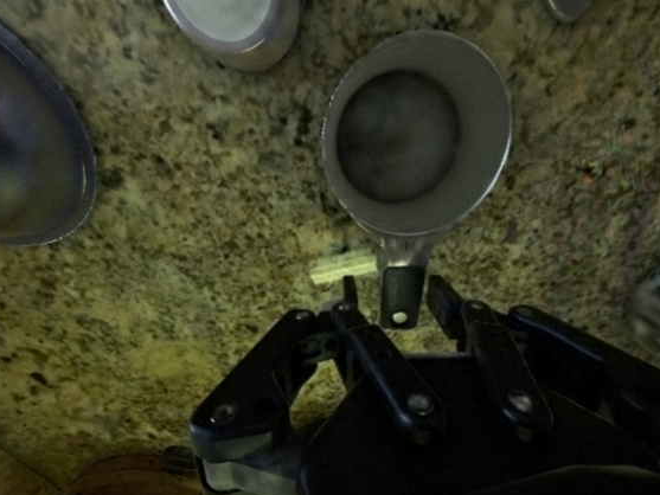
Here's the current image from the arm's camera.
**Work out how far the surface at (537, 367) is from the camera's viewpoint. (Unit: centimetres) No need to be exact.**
~10 centimetres

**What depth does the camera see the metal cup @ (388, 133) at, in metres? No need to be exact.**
~0.15 metres

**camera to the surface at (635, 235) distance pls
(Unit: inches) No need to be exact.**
~7 inches

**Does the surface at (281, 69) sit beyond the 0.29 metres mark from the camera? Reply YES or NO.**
NO

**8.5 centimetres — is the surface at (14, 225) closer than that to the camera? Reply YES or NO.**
NO

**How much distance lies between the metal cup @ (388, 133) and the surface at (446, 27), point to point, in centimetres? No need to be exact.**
~6 centimetres

